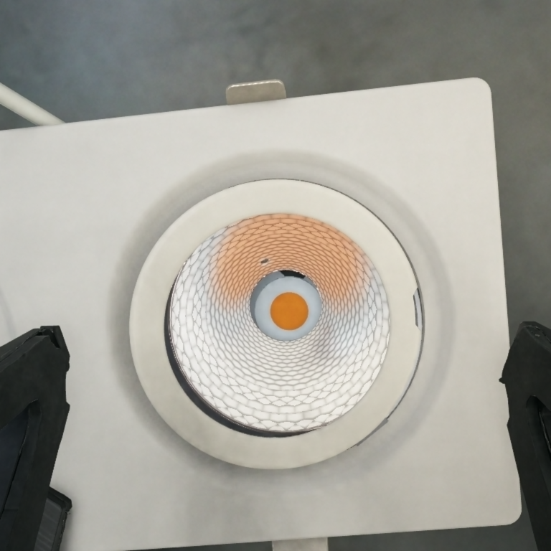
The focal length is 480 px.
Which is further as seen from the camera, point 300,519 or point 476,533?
point 476,533

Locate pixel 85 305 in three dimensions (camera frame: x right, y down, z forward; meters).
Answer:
(-0.058, 0.009, 0.147)

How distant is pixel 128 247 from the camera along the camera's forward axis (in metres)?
0.15

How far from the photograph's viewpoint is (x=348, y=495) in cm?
14.6

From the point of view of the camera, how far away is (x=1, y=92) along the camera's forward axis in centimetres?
13.6

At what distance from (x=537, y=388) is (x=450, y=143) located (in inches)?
3.20

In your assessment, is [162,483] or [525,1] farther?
[525,1]

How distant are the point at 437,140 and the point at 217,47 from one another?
14.3cm

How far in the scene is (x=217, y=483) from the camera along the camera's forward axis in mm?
148

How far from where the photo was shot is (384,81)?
0.762ft

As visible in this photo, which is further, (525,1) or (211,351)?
(525,1)

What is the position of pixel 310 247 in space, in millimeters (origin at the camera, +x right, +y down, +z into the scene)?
(13, -10, 173)

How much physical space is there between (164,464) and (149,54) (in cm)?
19.3

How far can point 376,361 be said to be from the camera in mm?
155

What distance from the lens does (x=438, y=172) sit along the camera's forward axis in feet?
0.46

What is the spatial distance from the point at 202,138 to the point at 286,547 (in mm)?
127

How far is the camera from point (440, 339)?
0.475 feet
